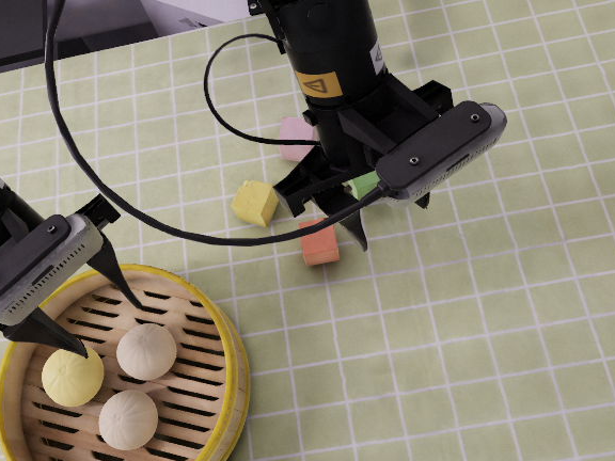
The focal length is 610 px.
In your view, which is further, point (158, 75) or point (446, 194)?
point (158, 75)

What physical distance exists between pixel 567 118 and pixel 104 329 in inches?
20.90

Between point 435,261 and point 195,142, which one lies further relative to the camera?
point 195,142

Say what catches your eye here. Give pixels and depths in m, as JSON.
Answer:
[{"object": "yellow block", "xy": [253, 206], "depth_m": 0.615}, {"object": "white bun", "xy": [139, 352], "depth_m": 0.539}, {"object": "yellow bun", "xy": [78, 375], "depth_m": 0.541}]

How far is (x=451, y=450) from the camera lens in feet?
1.781

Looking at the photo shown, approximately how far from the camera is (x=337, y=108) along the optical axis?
0.372 m

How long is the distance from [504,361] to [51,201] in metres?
0.508

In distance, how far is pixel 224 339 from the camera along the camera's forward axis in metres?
0.533

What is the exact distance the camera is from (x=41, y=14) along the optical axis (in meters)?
0.786

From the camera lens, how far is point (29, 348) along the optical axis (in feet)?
1.912

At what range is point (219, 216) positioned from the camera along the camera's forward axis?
0.652m

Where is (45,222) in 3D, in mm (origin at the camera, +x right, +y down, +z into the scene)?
(-172, -5, 396)

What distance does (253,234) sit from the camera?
2.102 ft

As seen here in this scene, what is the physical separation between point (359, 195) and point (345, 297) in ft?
0.340

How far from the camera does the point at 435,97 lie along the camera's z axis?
0.442m

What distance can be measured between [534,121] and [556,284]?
0.180 m

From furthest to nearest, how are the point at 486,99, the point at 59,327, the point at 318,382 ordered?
the point at 486,99 > the point at 318,382 > the point at 59,327

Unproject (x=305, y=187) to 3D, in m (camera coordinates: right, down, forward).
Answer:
(-0.001, -0.029, 0.413)
